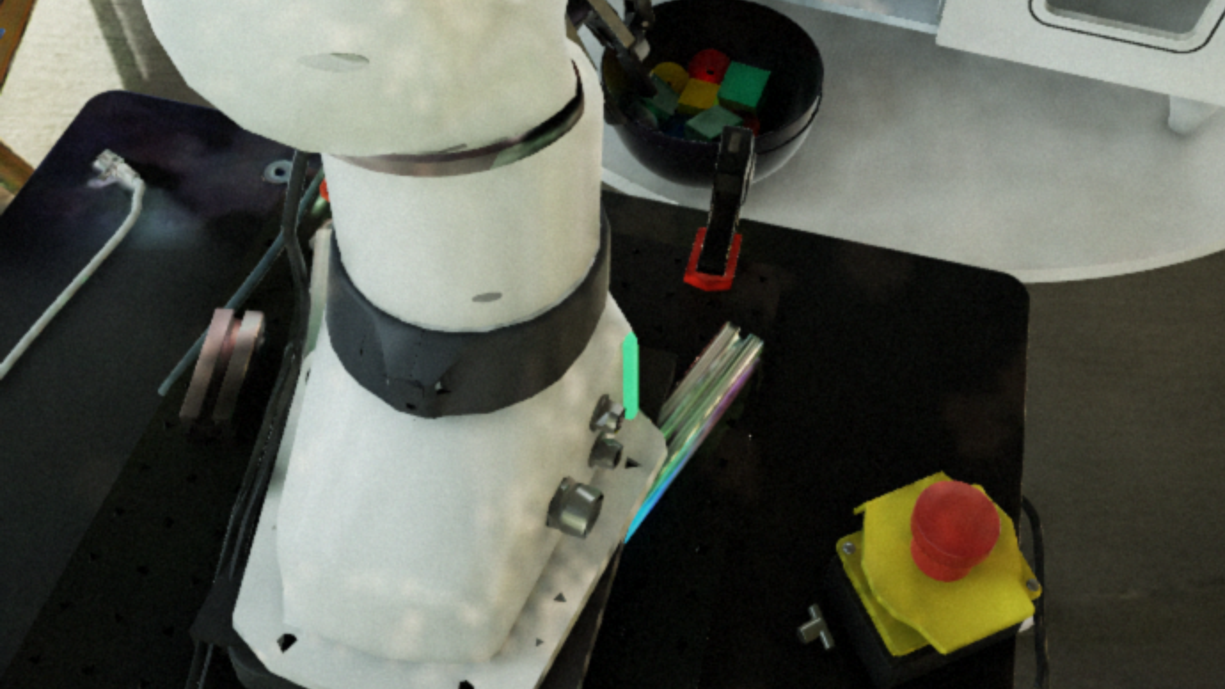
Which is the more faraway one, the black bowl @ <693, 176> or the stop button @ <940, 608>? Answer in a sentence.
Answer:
Comparing how far the black bowl @ <693, 176> and the stop button @ <940, 608> are from the camera, the farther is the black bowl.
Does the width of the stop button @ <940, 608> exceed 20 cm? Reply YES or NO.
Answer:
NO
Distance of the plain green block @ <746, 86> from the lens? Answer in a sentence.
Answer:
Looking through the camera, the plain green block @ <746, 86> is about 106.8 cm away.
